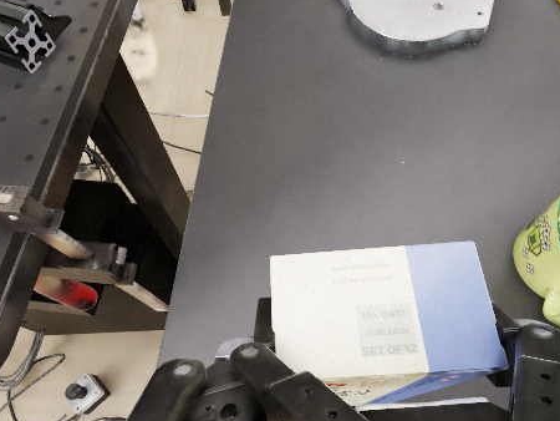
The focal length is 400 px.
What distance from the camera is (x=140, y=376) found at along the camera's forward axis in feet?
3.415

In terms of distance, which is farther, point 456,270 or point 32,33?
point 32,33

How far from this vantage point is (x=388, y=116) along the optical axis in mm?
450

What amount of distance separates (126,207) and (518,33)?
0.698m

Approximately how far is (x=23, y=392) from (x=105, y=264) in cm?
102.8

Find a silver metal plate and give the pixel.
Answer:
(426, 13)

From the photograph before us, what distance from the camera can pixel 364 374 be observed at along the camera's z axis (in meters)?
0.119

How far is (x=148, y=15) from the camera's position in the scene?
1742 millimetres

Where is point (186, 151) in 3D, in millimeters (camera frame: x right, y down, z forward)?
(-315, -189, 1400)

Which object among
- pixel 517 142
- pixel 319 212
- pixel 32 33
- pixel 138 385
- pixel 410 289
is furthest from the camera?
pixel 138 385

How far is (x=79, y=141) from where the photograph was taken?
0.308m

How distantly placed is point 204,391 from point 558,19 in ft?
1.987

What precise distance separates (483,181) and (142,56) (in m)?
1.525

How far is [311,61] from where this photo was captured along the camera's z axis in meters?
0.495

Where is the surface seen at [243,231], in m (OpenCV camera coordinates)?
(-0.035, 0.022, 0.390)

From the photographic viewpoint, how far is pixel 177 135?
1435 millimetres

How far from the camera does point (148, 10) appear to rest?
175.7 centimetres

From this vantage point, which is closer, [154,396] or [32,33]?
[154,396]
